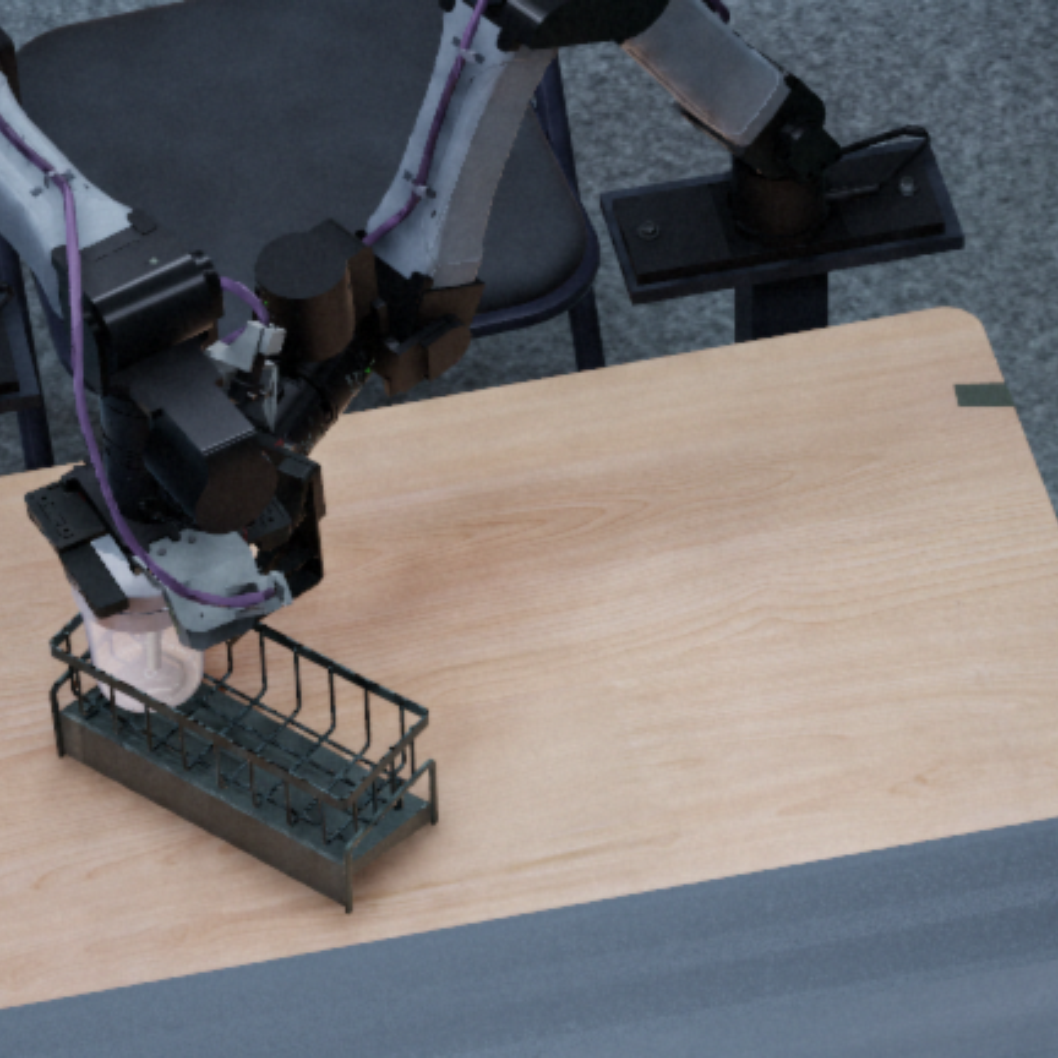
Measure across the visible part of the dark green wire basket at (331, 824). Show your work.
Real size: about 13.2 cm
Edges: (193, 823), (293, 639)
Size in the image = sqrt((293 - 193)^2 + (823 - 639)^2) = 209 px
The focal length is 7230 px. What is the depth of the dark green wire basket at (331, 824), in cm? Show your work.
Distance = focal length * real size / size in the image = 7230 * 13.2 / 209 = 456.6 cm
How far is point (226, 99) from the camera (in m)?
5.142
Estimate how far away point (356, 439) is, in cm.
468.7
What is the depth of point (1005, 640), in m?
4.551
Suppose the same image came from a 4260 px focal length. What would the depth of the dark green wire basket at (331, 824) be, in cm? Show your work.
Distance = focal length * real size / size in the image = 4260 * 13.2 / 209 = 269.1 cm
